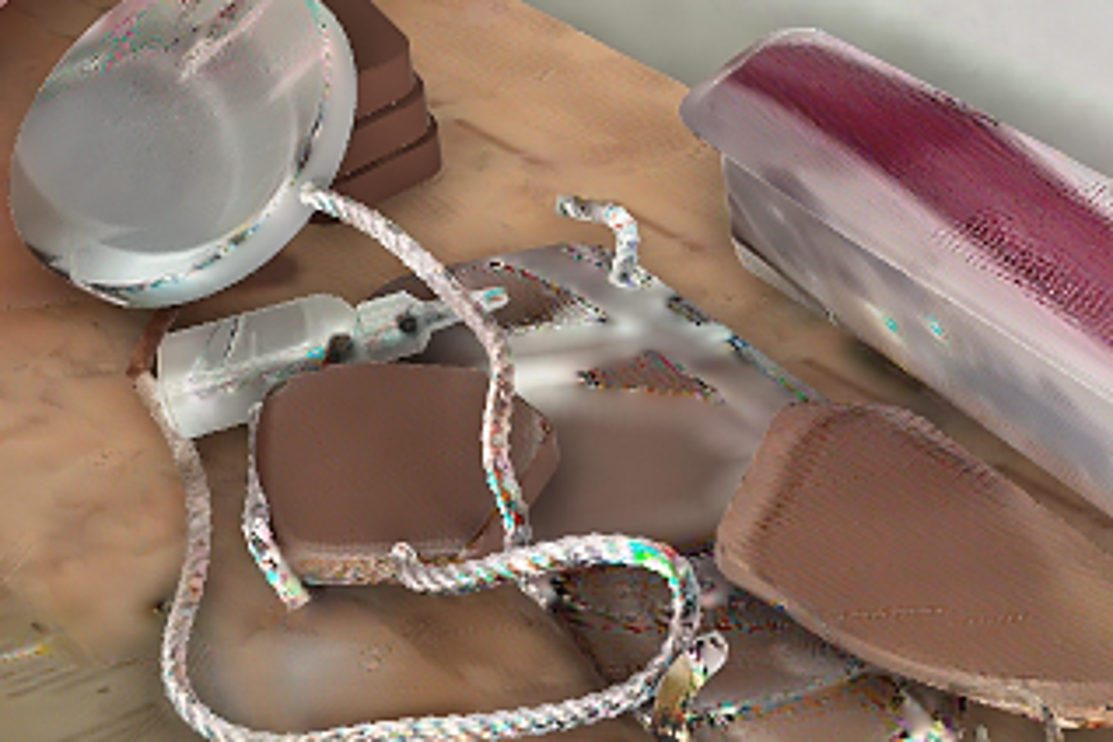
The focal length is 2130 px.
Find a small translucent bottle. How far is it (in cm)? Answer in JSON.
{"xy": [236, 379], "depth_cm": 56.1}
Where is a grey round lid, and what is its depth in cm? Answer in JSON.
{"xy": [134, 162], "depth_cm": 60.8}
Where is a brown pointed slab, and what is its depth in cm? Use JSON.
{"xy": [806, 530], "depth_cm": 51.8}
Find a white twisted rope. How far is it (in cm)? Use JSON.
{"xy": [183, 701], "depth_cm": 50.1}
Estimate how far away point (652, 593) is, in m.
0.524
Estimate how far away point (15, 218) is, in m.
0.623
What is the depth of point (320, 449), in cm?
53.9
